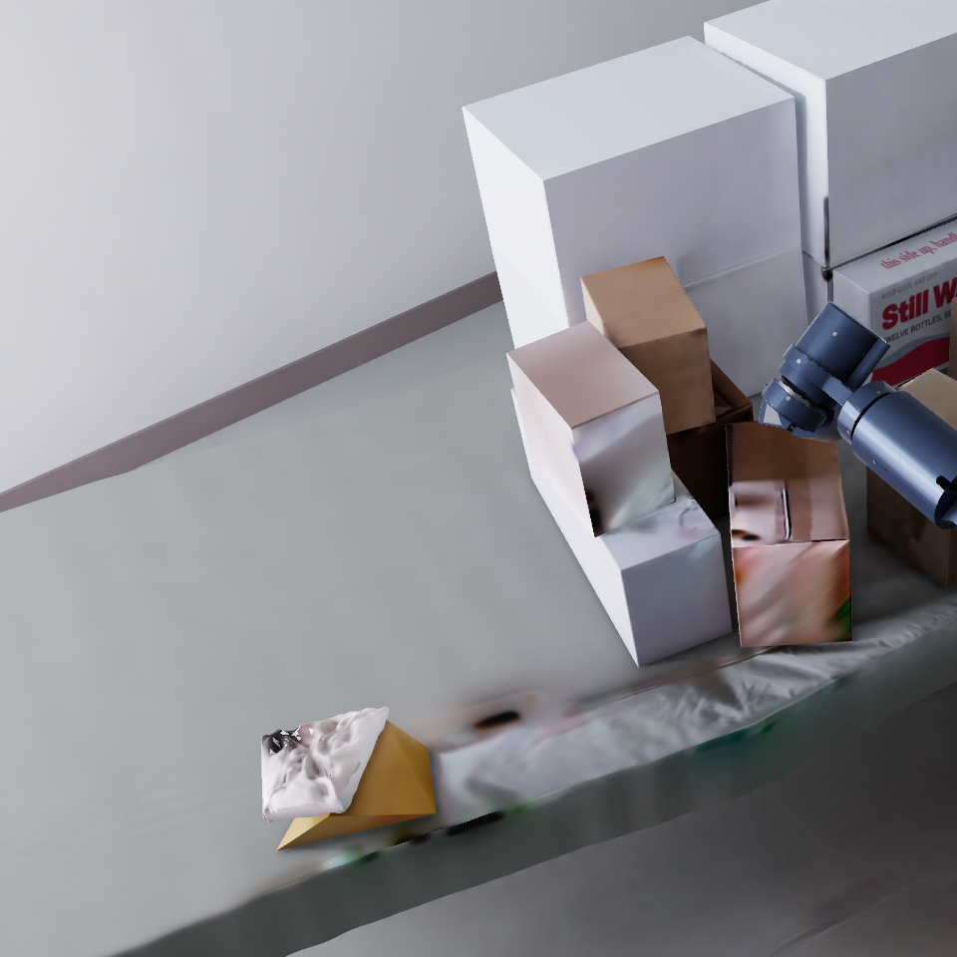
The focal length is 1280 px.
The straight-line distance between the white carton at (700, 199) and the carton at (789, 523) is 1.7 feet.
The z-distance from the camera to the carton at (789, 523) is 4.8 feet.
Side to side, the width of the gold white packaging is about 0.4 feet.
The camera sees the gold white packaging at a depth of 4.5 feet.
